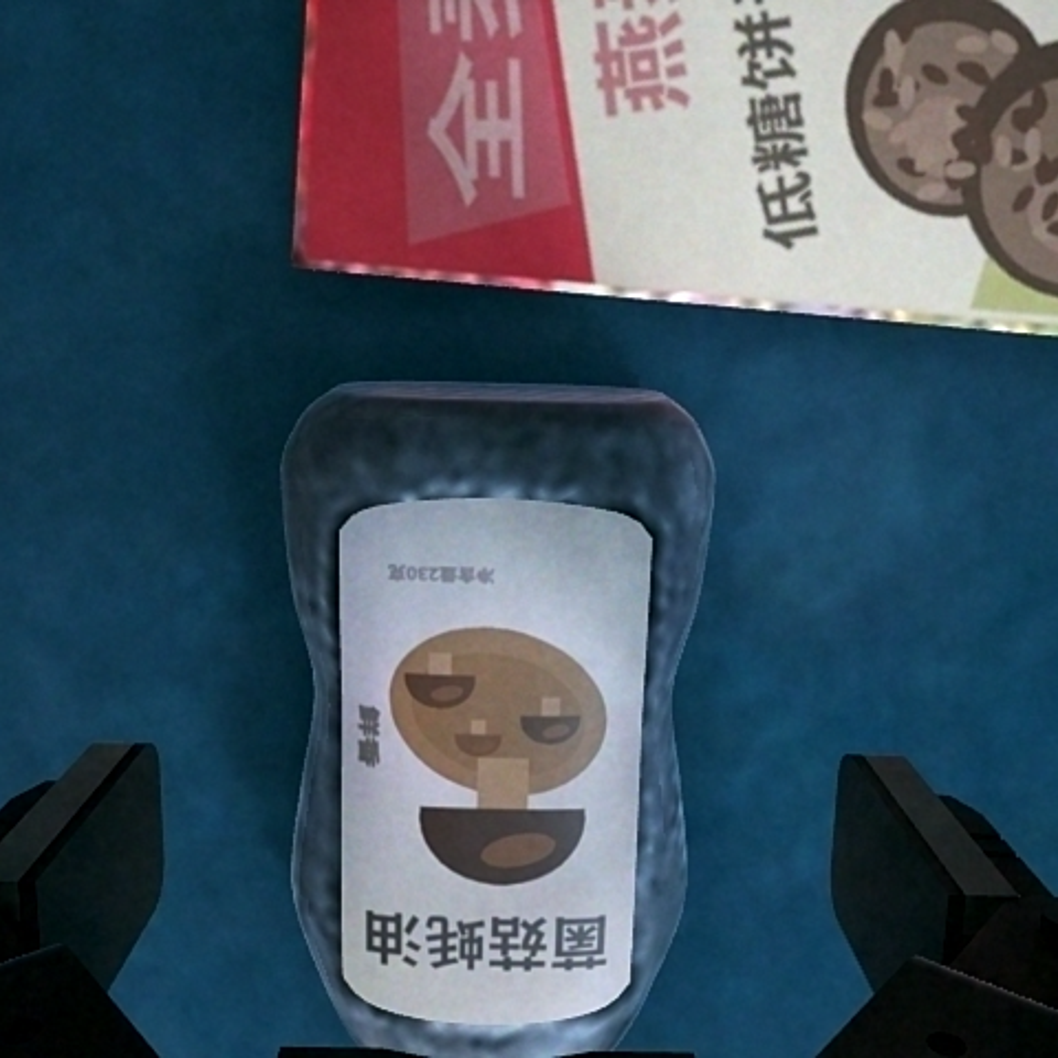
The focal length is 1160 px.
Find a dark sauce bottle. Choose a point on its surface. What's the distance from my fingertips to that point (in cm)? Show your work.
Where the fingertips would meet: pixel (499, 798), depth: about 15.3 cm
Dark sauce bottle: pixel (532, 613), depth: about 17.4 cm
Ahead = object depth - fingertip depth = 17.4 - 15.3 = 2.1 cm
Right of the fingertips: about 0.4 cm
Down from the fingertips: about -2.3 cm
Straight-line distance = sqrt(ahead^2 + right^2 + down^2) = sqrt(2.1^2 + 0.4^2 + (-2.3)^2) = 3.1 cm
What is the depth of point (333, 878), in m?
0.187
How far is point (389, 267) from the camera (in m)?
0.168
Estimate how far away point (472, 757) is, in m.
0.179
